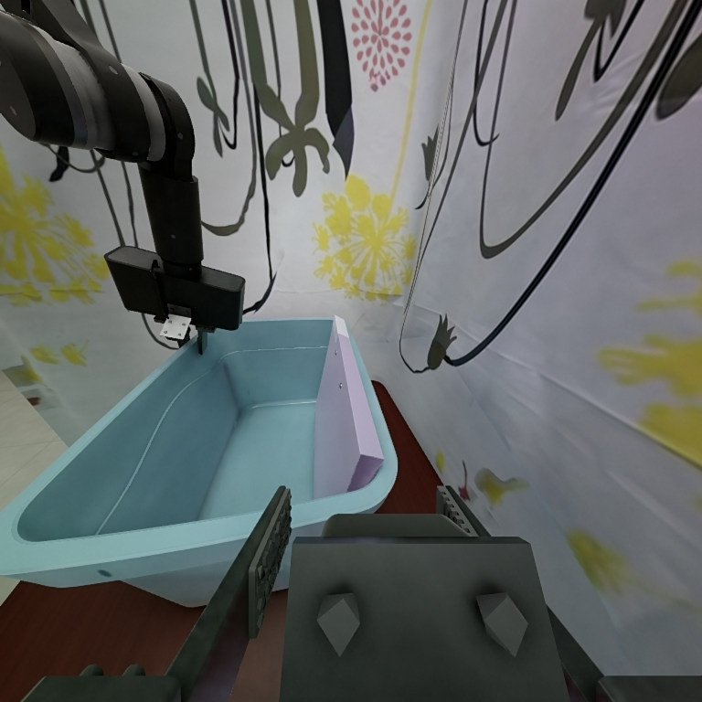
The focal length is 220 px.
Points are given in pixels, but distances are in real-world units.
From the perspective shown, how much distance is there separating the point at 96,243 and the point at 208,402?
0.344 meters

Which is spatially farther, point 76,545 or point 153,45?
point 153,45

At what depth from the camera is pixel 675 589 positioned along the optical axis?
0.150 metres

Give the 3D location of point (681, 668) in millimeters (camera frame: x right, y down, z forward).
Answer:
(229, 220, 151)

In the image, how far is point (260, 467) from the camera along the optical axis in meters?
0.413

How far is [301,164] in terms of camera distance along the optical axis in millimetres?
378

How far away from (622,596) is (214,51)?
2.480 ft

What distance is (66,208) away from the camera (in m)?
0.359

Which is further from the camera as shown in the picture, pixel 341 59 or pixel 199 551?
pixel 341 59

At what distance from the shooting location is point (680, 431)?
0.464 feet

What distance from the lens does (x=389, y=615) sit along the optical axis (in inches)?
0.88

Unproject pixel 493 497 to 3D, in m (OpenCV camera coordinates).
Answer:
(0.192, 0.198, 0.293)

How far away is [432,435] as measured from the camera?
1.384 feet

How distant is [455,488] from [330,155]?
60.9 cm

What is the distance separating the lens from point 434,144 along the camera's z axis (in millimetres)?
365

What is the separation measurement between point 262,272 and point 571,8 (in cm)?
48.3

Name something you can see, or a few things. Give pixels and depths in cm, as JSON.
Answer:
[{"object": "purple folder", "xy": [343, 405], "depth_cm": 25.0}]

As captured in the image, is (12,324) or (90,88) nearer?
(90,88)
